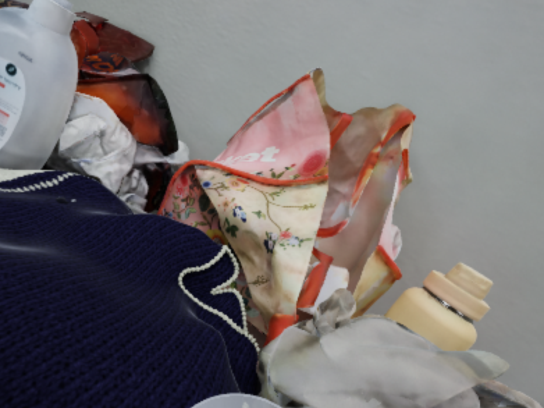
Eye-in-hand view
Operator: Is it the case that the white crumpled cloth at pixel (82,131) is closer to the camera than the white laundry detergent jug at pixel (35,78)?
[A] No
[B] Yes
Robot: [A] No
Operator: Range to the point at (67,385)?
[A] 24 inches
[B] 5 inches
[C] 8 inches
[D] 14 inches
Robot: [C] 8 inches
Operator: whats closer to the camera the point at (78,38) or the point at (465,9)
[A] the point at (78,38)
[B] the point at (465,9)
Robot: [A] the point at (78,38)
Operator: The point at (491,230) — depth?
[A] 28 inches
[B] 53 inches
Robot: [A] 28 inches
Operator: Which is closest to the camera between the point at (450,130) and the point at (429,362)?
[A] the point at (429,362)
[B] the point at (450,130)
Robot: [A] the point at (429,362)
